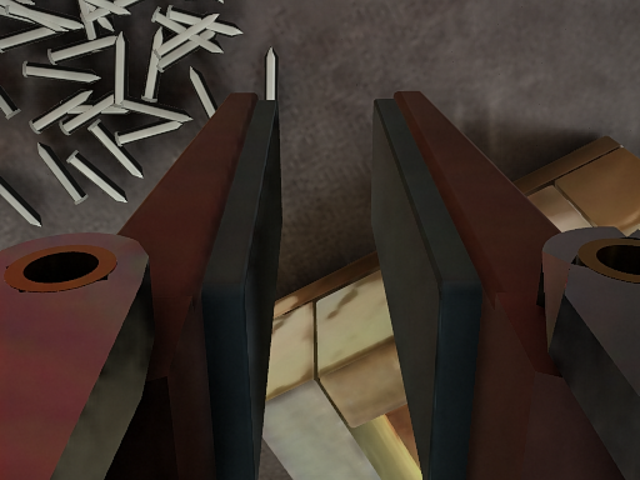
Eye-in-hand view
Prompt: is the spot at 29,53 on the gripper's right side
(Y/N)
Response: N.

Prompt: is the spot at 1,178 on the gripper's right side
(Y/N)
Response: N.

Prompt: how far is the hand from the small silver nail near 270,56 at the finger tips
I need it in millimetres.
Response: From the fingertips, the distance to the small silver nail near 270,56 comes to 40 millimetres.

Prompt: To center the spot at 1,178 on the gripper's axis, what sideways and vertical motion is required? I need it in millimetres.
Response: The in-plane displacement from the gripper axis to the spot at 1,178 amounts to 65 millimetres left and 14 millimetres down.

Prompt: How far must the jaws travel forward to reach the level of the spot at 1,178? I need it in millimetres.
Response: Counting only the direction the gripper points, the spot at 1,178 is ahead of the jaw tips by 37 millimetres.

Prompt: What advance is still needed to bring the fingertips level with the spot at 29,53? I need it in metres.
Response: The axial distance from the jaws to the spot at 29,53 is 0.040 metres.

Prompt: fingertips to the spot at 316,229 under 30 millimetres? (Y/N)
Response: N.

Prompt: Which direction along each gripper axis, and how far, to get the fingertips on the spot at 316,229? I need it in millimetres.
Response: Using the gripper's own axes, the move from the fingertips to the spot at 316,229 is 1 millimetre to the left, 27 millimetres down and 40 millimetres forward.

